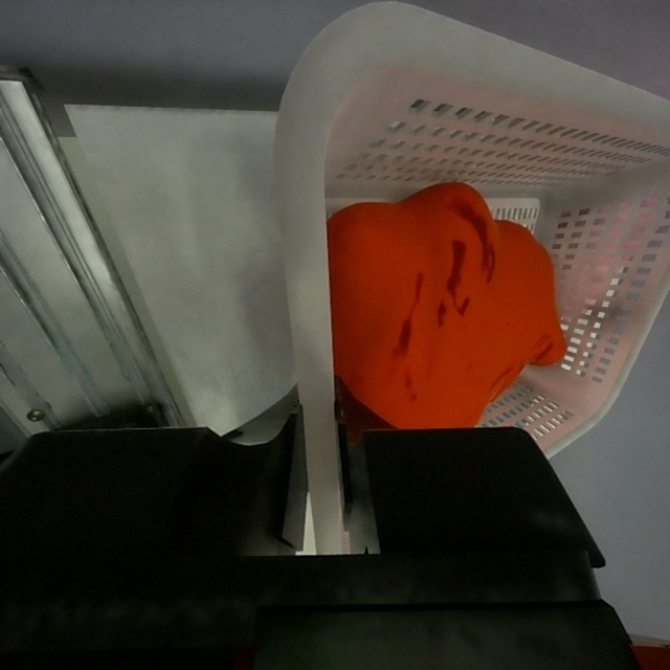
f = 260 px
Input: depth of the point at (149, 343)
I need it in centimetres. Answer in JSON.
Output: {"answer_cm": 21.8}
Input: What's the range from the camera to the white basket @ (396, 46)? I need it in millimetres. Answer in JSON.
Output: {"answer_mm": 67}
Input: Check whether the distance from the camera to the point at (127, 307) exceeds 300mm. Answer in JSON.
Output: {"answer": false}
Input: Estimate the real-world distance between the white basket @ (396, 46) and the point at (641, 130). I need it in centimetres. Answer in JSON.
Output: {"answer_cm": 16.7}
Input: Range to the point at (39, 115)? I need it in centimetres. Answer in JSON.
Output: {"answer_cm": 14.0}
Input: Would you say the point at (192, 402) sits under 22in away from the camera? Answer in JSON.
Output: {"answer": true}
